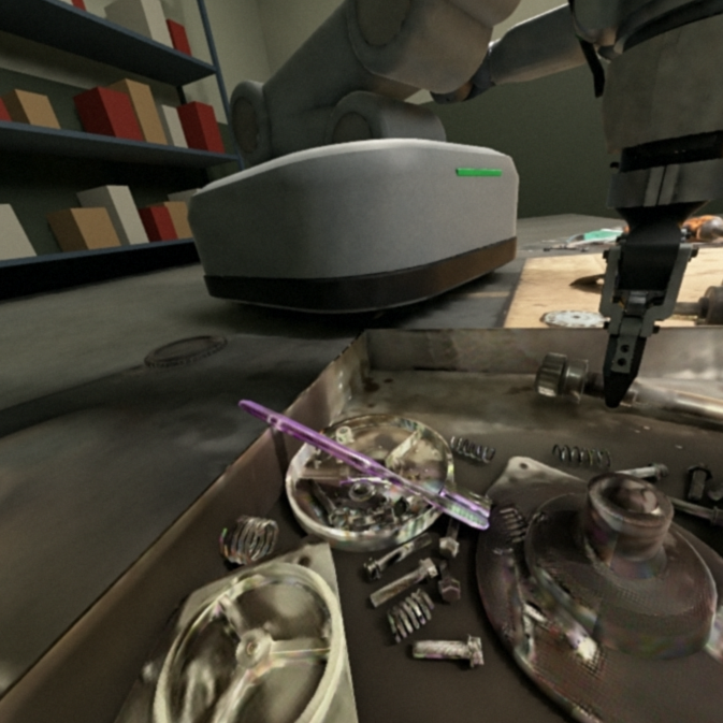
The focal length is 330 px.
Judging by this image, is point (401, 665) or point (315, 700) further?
point (401, 665)

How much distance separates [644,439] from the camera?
8.57 inches

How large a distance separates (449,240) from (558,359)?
0.303 meters

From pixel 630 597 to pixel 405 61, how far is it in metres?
0.630

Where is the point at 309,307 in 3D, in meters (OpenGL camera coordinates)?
(-0.076, 0.079, -0.505)

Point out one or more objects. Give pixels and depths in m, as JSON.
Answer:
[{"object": "purple brush", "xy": [472, 511], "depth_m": 0.167}, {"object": "dark flanged metal disc", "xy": [562, 559], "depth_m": 0.124}, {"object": "silver coil spring", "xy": [259, 531], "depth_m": 0.168}, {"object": "round metal dish", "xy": [367, 499], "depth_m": 0.197}]

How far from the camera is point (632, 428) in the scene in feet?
0.756

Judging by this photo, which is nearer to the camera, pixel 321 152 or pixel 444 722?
pixel 444 722

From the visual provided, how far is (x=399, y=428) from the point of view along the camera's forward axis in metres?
0.265

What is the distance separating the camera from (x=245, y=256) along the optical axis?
0.582 m

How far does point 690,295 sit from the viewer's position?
472mm

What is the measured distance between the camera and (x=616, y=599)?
10.8 centimetres

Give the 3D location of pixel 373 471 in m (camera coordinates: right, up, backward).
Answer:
(0.007, -0.063, -0.184)

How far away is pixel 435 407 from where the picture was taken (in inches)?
11.51

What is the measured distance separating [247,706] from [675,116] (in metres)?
0.316

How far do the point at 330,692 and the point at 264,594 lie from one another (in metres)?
0.051

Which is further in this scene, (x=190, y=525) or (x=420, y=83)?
(x=420, y=83)

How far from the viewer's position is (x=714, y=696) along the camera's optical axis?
9.4 centimetres
